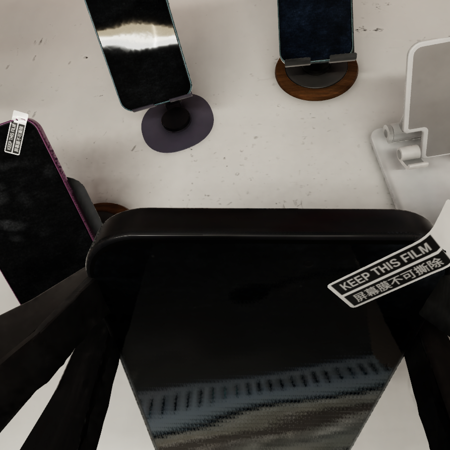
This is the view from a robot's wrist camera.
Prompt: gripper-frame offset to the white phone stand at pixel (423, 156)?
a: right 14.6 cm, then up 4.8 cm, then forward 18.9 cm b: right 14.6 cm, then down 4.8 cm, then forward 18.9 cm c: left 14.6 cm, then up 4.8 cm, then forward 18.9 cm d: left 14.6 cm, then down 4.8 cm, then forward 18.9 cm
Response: b

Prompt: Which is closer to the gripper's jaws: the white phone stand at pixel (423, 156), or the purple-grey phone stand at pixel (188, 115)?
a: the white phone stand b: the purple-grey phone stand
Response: a

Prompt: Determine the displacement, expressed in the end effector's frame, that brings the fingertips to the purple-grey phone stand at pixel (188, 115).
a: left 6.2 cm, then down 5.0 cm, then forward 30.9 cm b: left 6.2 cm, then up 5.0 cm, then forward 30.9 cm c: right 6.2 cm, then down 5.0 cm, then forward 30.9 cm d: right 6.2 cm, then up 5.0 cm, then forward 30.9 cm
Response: a

